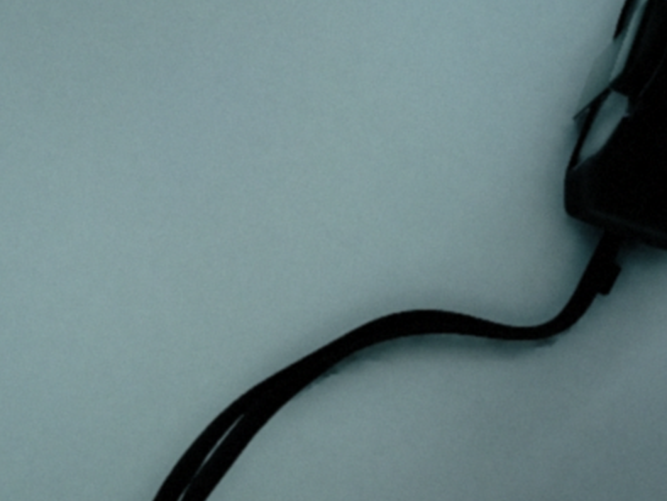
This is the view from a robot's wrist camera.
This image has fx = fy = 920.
Along the camera's viewing axis, pixel column 486, row 256 is 29.2 centimeters out.
Along the camera's viewing axis, pixel column 271, row 493 is 27.6 centimeters out.
Along the camera's viewing axis, pixel column 27, row 220 is 28.3 centimeters out.
Along the camera's viewing axis, pixel column 193, row 31 is 29.6 centimeters out.
Along the camera's viewing axis, pixel column 185, row 51 is 29.5 centimeters out.
Along the camera's viewing axis, pixel column 295, row 121 is 29.4 centimeters out.
